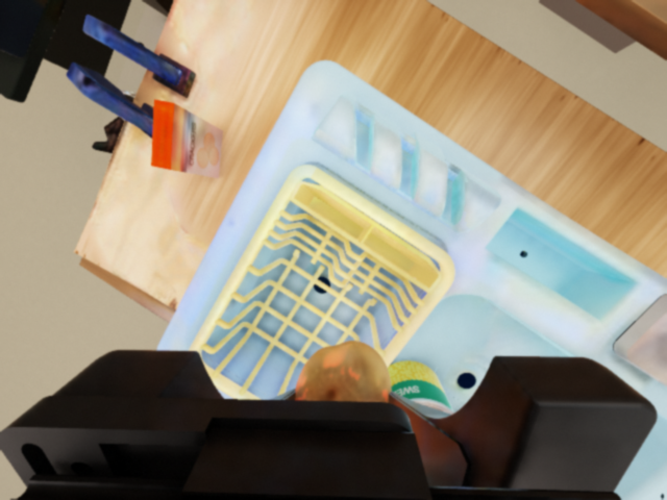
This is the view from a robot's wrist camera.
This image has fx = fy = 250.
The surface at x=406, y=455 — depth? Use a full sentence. The range from the camera to the surface at x=406, y=455 is 0.033 m.
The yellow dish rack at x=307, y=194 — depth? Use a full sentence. The range from the camera to the yellow dish rack at x=307, y=194 is 0.183 m.
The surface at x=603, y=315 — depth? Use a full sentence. The range from the camera to the surface at x=603, y=315 is 0.166 m.
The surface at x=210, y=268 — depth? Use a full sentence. The range from the camera to the surface at x=210, y=268 is 0.184 m.
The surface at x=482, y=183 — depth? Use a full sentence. The range from the camera to the surface at x=482, y=183 is 0.145 m.
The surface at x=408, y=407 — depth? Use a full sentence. The range from the camera to the surface at x=408, y=407 is 0.100 m.
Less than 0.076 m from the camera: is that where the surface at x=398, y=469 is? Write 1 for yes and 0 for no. 1
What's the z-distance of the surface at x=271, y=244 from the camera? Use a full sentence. The camera is separated from the surface at x=271, y=244 by 0.170 m.
